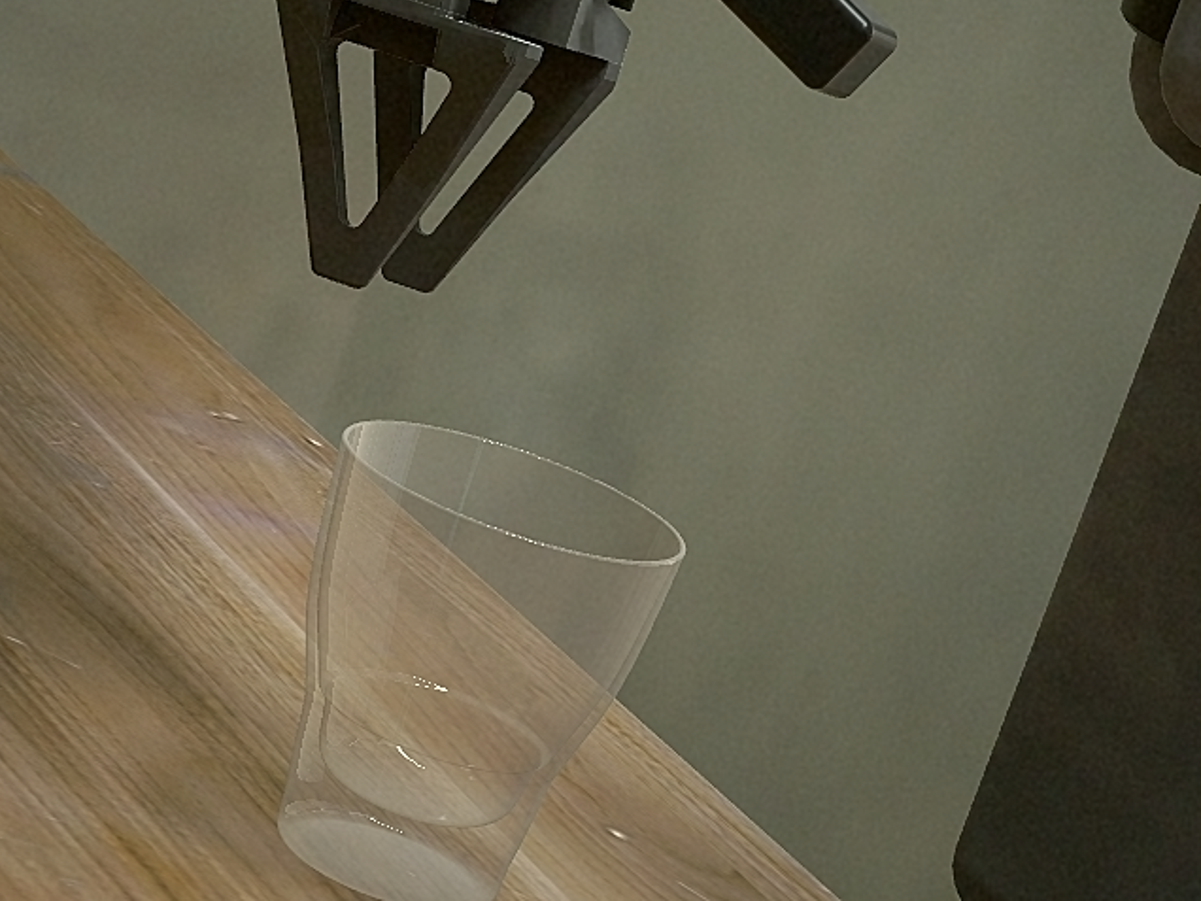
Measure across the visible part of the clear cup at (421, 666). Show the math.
True size ≈ 7.8 cm
Edge pixels: (306, 637), (604, 712)
Size in pixels = √((604 - 306)² + (712 - 637)²) = 307 px
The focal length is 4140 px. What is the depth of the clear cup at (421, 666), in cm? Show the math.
Depth = focal length × true size / size in pixels = 4140 × 7.8 / 307 = 105.2 cm
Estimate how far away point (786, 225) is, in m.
2.219
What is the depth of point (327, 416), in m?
2.135
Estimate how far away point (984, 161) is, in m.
2.261
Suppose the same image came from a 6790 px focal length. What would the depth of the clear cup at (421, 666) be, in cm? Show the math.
Depth = focal length × true size / size in pixels = 6790 × 7.8 / 307 = 172.5 cm
